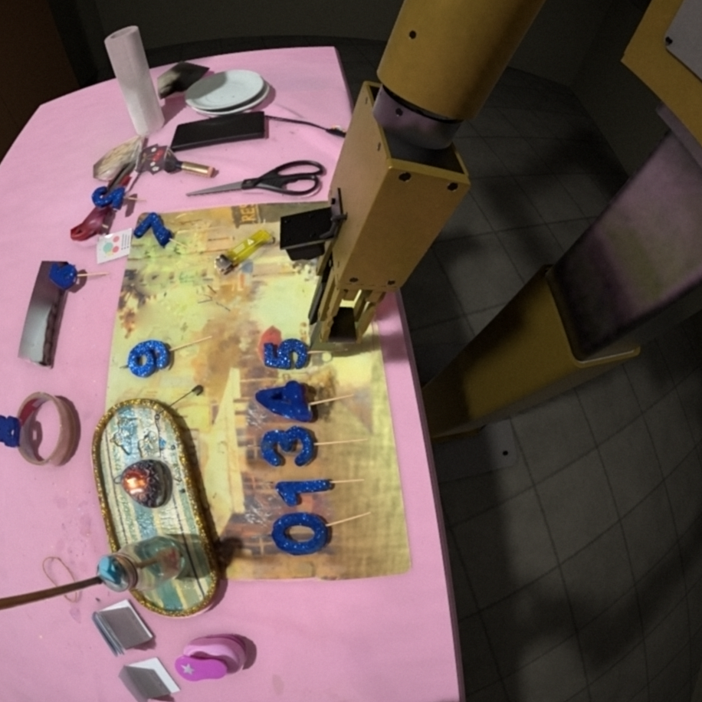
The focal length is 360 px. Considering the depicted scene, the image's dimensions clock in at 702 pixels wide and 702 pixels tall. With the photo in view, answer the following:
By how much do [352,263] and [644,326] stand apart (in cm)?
35.4

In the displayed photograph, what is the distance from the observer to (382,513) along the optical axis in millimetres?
341

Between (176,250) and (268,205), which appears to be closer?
(176,250)

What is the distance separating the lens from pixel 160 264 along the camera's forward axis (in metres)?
0.419

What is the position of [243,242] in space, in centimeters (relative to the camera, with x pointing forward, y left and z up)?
(42.9, 13.7, 13.6)

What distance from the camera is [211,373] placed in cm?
37.6

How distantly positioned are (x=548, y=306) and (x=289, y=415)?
0.371 m

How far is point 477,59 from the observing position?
96 millimetres

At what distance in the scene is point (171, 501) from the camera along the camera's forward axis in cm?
31.8

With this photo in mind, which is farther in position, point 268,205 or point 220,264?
point 268,205

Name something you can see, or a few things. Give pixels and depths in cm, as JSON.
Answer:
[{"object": "white paper towel roll", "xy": [116, 44], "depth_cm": 32.6}, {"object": "pink star paper punch", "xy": [218, 653], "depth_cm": 24.7}, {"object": "scissors", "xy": [264, 185], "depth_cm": 46.8}, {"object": "glass bottle", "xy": [155, 560], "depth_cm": 25.2}]

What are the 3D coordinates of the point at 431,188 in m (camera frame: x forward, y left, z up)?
(0.141, -0.035, 0.069)

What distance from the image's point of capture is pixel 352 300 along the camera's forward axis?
0.228 metres

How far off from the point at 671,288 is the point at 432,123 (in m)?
0.303

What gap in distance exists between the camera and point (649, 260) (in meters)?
0.271

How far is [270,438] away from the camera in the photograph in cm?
34.9

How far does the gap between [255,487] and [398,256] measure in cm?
27.2
